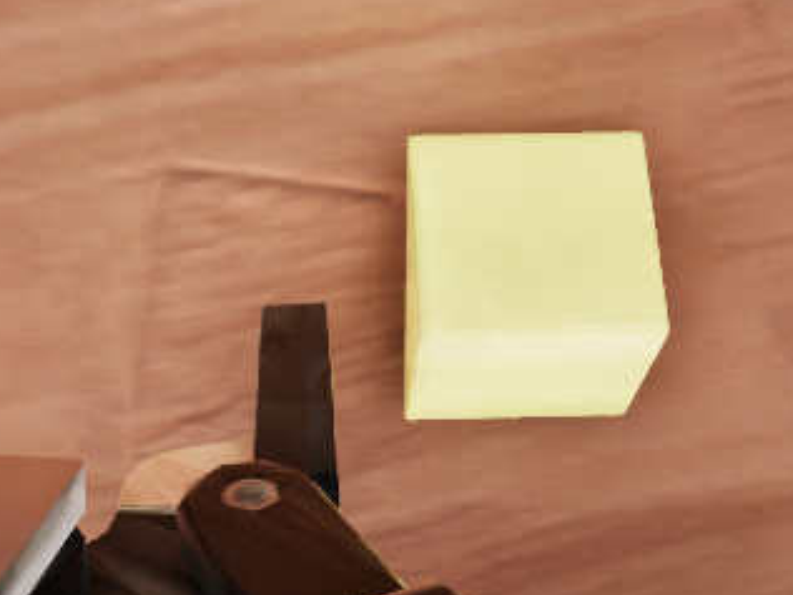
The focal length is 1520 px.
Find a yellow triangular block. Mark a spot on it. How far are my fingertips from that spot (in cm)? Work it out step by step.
Where the fingertips would meet: at (577, 360), depth ≈ 17.2 cm
Yellow triangular block: at (575, 222), depth ≈ 18.7 cm
Forward = object depth - fingertip depth = 18.7 - 17.2 = 1.5 cm
Right of the fingertips ≈ 0.2 cm
Down from the fingertips ≈ -1.5 cm
Total distance = sqrt(forward^2 + right^2 + down^2) = sqrt(1.5^2 + 0.2^2 + (-1.5)^2) = 2.1 cm
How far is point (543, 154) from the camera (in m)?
0.191
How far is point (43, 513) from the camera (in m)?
0.112
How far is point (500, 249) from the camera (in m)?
0.185
